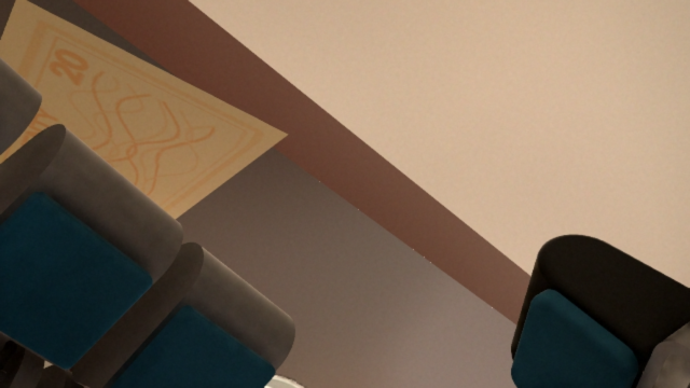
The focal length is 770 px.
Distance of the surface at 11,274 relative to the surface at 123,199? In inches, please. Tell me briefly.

Roughly 0.7 inches in a straight line.

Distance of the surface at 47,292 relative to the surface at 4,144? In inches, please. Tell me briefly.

Roughly 0.9 inches in a straight line.

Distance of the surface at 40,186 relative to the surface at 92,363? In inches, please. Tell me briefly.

Roughly 1.5 inches in a straight line.

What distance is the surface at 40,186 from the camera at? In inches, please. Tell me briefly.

4.1 inches from the camera.

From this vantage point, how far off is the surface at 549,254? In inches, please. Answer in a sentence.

That's 4.8 inches.

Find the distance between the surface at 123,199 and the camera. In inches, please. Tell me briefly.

Somewhere near 4.4 inches.

